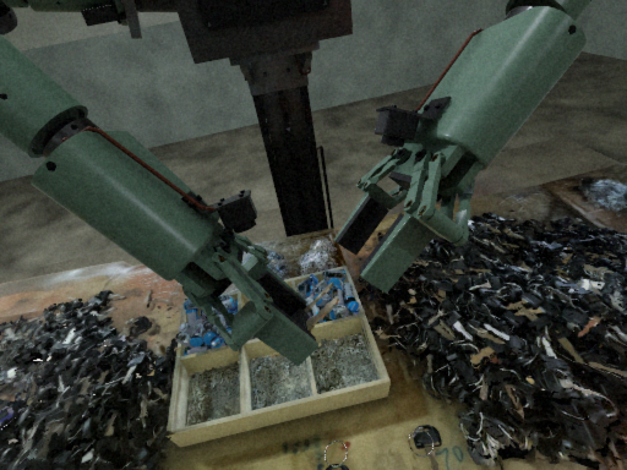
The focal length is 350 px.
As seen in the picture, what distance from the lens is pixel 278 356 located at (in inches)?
17.87

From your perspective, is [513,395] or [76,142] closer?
[76,142]

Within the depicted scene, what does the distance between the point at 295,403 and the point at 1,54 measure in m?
0.37

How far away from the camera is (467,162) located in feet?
0.77

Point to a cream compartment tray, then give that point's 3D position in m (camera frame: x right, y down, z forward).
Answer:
(175, 420), at (-0.152, 0.204, 0.386)

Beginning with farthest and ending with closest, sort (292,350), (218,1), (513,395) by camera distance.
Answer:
(218,1)
(513,395)
(292,350)

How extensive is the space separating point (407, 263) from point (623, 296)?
0.34 m

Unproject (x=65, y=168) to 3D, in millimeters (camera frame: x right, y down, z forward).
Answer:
(-134, -36, 189)

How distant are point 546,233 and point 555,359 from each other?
26.9cm

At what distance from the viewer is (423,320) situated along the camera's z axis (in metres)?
0.45

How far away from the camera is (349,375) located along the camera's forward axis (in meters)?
0.42

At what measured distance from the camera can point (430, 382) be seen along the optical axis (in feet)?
1.30

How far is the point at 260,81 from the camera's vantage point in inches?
32.17

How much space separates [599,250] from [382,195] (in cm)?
38.3

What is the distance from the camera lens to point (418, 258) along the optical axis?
0.54 metres

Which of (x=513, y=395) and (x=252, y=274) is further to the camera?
(x=513, y=395)

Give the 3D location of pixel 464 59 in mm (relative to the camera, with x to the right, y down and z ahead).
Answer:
(114, -132, 264)

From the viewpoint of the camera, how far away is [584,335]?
1.242 ft
